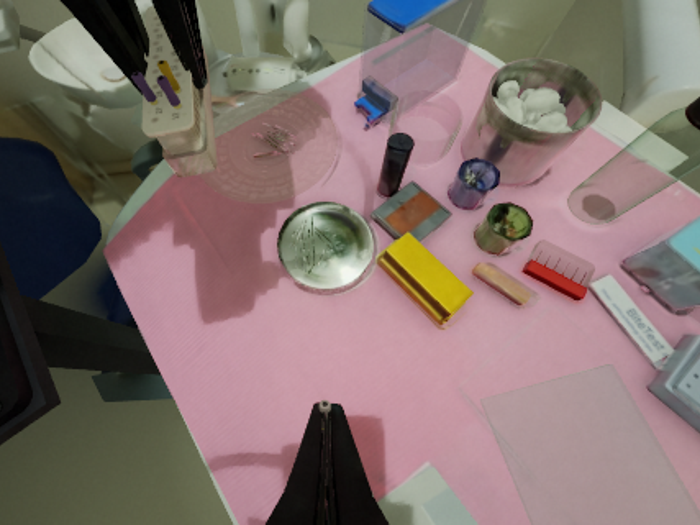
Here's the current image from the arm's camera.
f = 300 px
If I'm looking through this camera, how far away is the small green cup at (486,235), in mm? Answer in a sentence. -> The distance from the camera to the small green cup at (486,235) is 231 mm.
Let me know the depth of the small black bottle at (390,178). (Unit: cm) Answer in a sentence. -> Relative to the camera, the small black bottle at (390,178) sits at a depth of 23.7 cm.
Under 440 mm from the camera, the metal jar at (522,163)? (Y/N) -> Y
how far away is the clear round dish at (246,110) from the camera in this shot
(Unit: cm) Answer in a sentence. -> In camera coordinates, the clear round dish at (246,110) has a depth of 28.4 cm.
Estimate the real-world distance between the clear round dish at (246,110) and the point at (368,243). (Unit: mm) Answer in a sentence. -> The point at (368,243) lies at a distance from the clear round dish at (246,110) of about 178 mm.
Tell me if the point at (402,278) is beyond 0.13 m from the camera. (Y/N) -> Y
